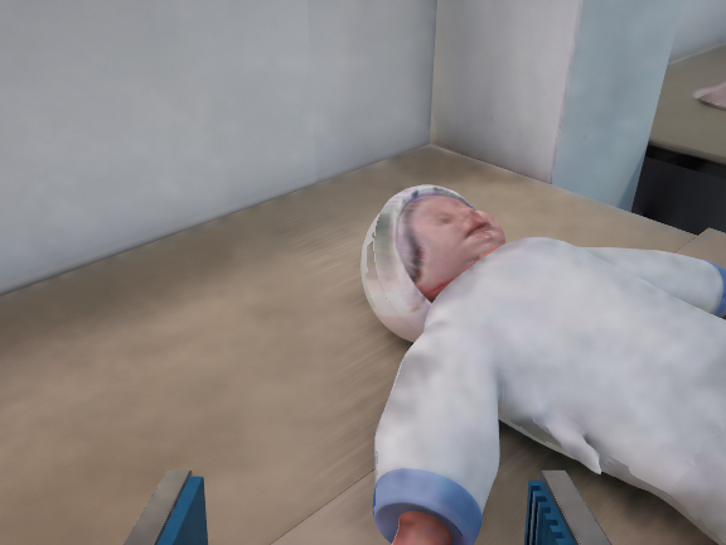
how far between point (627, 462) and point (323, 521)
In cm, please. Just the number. 18
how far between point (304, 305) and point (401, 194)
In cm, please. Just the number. 15
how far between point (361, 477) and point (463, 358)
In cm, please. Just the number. 11
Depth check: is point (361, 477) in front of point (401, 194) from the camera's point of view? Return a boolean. true
